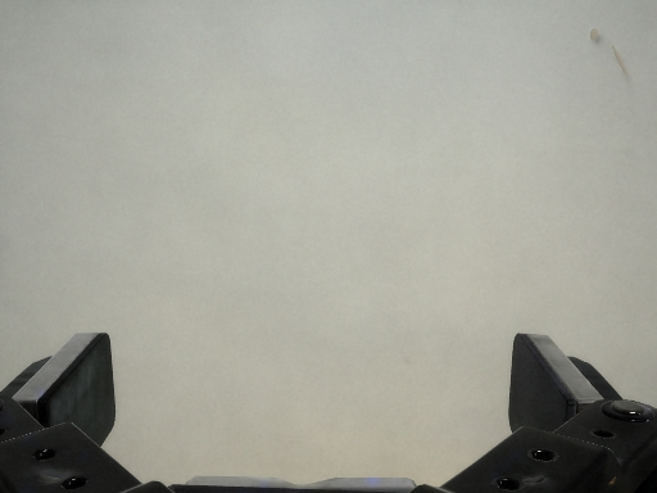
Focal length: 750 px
Query: aim check on the point at (339, 457), tolerance 5 centimetres
Write 1 for yes and 0 for no.
Result: 0
Query: Does aligning the hand with the point at (634, 376) involve moving right? Write 1 for yes and 0 for no.
Result: 1
Query: How far away from the fingertips is the point at (322, 324)? Tell me briefly.
Result: The point at (322, 324) lies roughly 10.0 centimetres from the fingertips.
Query: What's the along-axis gap between the gripper tips and the point at (339, 457)? Answer in a sentence.
Result: Ignoring sideways offset, the point at (339, 457) is ahead of the fingertips along the gripper's pointing direction by 9.8 centimetres.
Query: what is distance of the point at (634, 376) to the camera
Answer in a sentence.
Result: Seen from the camera, the point at (634, 376) lies at a depth of 28.8 centimetres.
Query: Up or down, in the image from the gripper's camera, to point the fingers at the point at (634, 376)? Answer in a sentence.
Result: For pointing at the point at (634, 376), the required shift in the wrist image is down.
